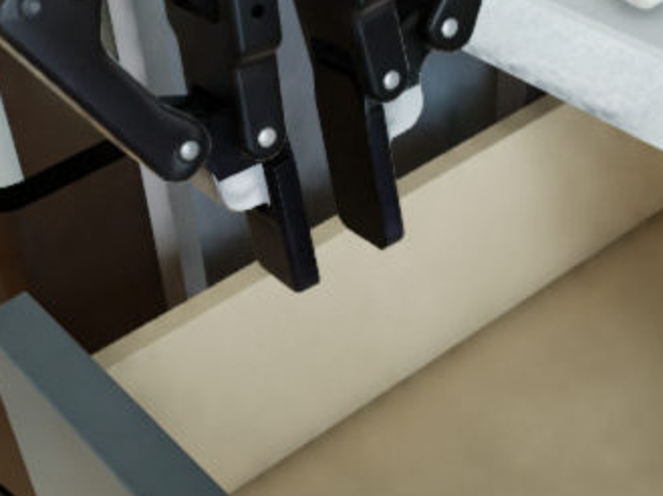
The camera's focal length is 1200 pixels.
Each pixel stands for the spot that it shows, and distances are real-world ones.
Between the spot at pixel <563, 333> and the spot at pixel <365, 466>, the distance is 5.1 inches.
Out of the spot at pixel <563, 333> and the spot at pixel <121, 263>, the one further from the camera is the spot at pixel <563, 333>.
Measured from the camera, the spot at pixel <365, 466> is 21.6 inches away.
In this photo, of the spot at pixel <458, 253> and the spot at pixel <267, 27>, the more distant one is the spot at pixel <458, 253>.
The distance between the camera and the spot at pixel <492, 420> comes out to 22.3 inches.
The distance between the camera and the spot at pixel <583, 222> comes out to 24.8 inches.
The 3D distance between the spot at pixel <121, 263> and the spot at pixel <492, 420> comes to 7.4 inches.
